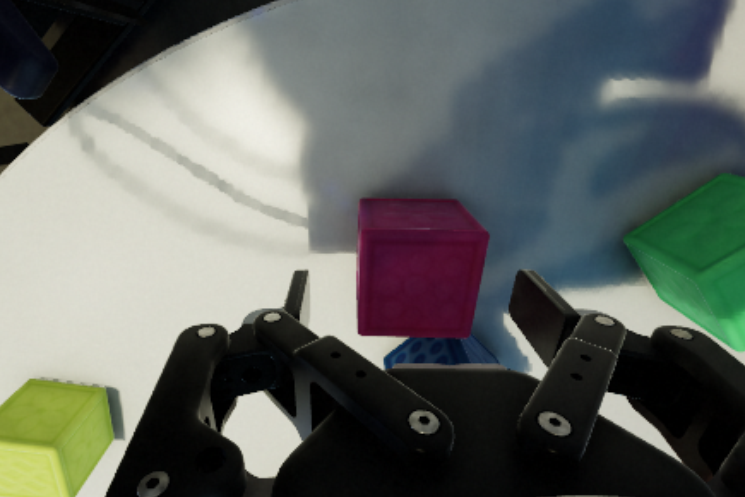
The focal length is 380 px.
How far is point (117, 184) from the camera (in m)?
0.206
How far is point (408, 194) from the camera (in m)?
0.205
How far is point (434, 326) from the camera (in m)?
0.178
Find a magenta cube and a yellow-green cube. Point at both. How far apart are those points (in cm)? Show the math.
Magenta cube: at (406, 299), depth: about 17.2 cm
Yellow-green cube: at (40, 443), depth: about 22.8 cm
Offset across the image: about 22.7 cm
Depth offset = 22.8 - 17.2 = 5.6 cm
Total distance = sqrt(offset across the image^2 + depth offset^2) = sqrt(22.7^2 + 5.6^2) = 23.4 cm
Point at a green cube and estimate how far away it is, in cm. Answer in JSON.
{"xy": [727, 252], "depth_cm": 16.4}
